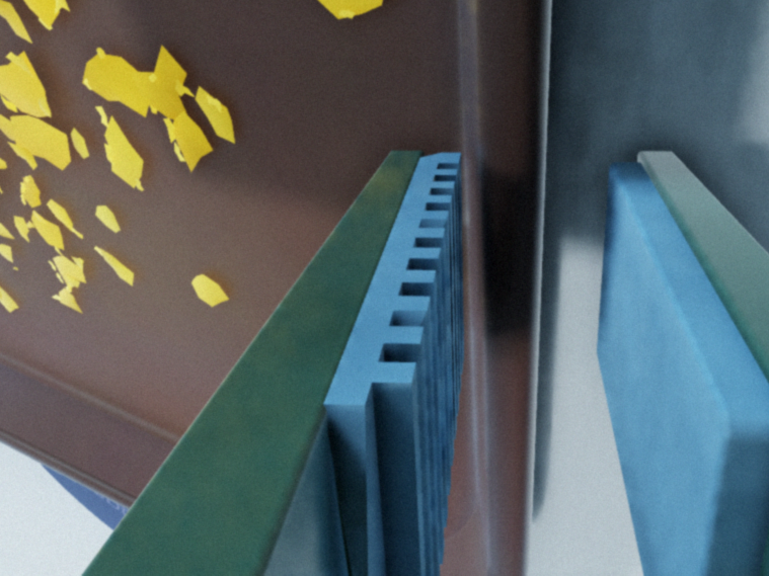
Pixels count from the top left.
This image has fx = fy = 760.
Operator: Which way to the spot at pixel column 53, row 192 from the tool tip, left or right?
Robot: To bring the tool in line with the spot at pixel column 53, row 192, nudge it left.
Operator: Give the lateral move that would center the gripper on the spot at pixel column 105, row 469.
Robot: Compared with the fingertips, the spot at pixel column 105, row 469 sits off to the side by 9.9 cm to the left.
Operator: From the fingertips, how would one move along the gripper's axes to arrive at the spot at pixel column 423, row 63?
Robot: From the current fingertip position, the spot at pixel column 423, row 63 is reached by moving 1.2 cm to the left, 1.9 cm up and 1.5 cm forward.
Operator: Range to the spot at pixel column 105, row 469?
Robot: Seen from the camera, the spot at pixel column 105, row 469 lies at a depth of 18.7 cm.
